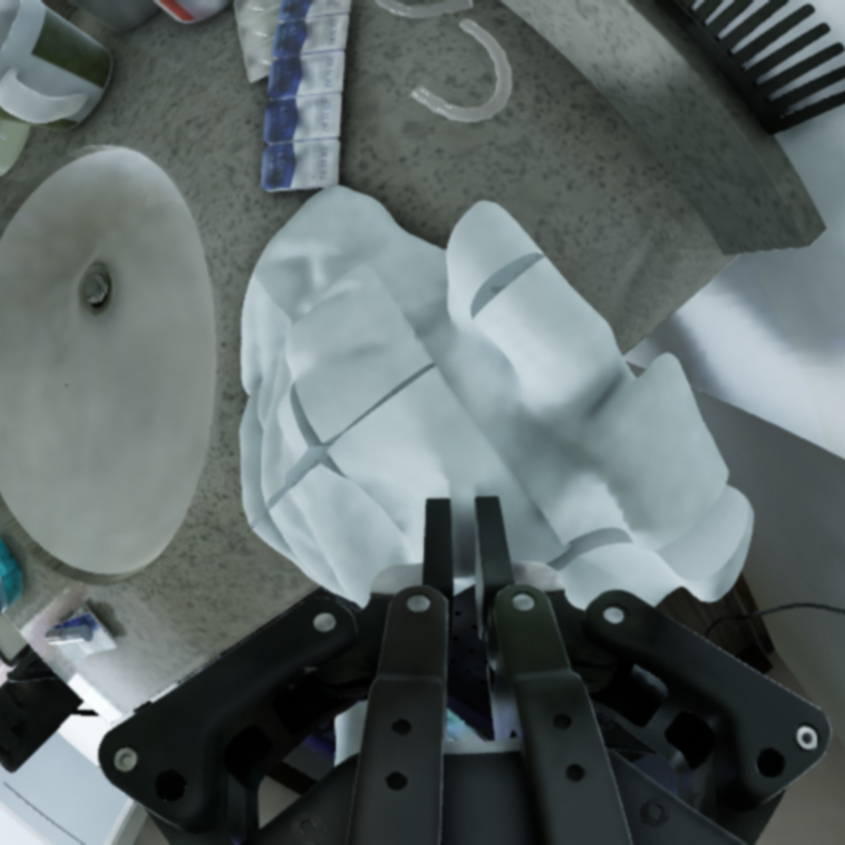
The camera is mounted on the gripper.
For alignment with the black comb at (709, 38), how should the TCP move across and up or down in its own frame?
Right 10.4 cm, up 18.3 cm
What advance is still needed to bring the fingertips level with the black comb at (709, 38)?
5.3 cm
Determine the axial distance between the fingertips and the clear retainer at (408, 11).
14.9 cm
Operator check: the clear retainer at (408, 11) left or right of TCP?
Left
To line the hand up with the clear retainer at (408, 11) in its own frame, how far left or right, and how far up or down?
Left 2.6 cm, up 23.2 cm
